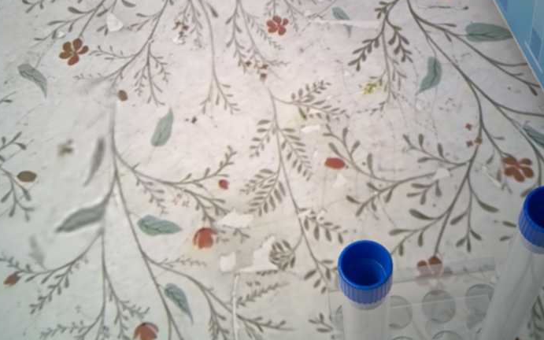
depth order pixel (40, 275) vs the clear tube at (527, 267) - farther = pixel (40, 275)
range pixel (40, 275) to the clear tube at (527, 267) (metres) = 0.263
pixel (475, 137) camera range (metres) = 0.453
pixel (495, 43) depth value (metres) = 0.484
